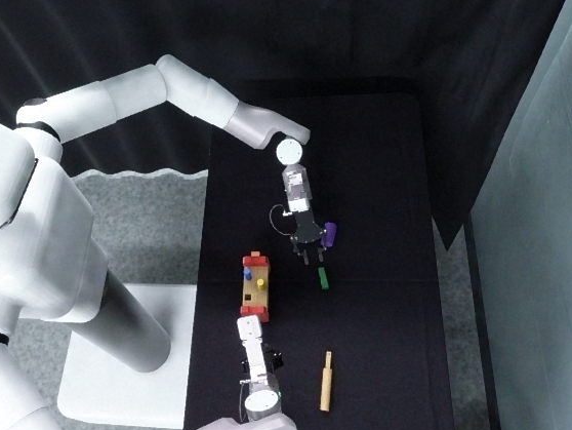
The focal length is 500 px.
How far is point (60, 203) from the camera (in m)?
0.900
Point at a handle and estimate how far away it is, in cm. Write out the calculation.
Position in the image: (326, 381)
Edges: (324, 410), (328, 352)
Apparent span = sqrt((328 - 324)**2 + (410 - 352)**2) = 58 px
Actual span ~ 12.9 cm
Depth = focal length * actual span / apparent span = 500 * 12.9 / 58 = 111.2 cm
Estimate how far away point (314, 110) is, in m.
1.482
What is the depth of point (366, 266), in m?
1.260
